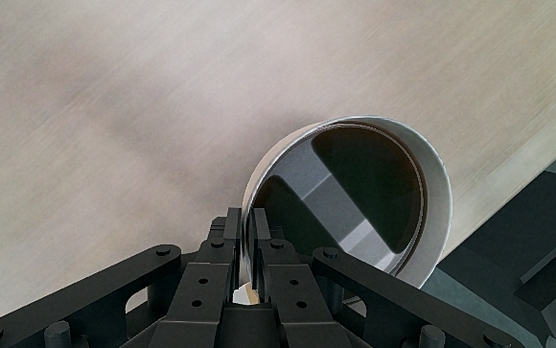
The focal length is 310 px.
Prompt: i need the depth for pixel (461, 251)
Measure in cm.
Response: around 41.7 centimetres

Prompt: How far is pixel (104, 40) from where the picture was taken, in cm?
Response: around 17.5 centimetres

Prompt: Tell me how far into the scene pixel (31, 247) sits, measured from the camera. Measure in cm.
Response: around 19.3 centimetres

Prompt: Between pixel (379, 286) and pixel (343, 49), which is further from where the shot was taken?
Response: pixel (343, 49)

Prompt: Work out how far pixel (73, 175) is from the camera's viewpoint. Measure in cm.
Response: around 18.9 centimetres

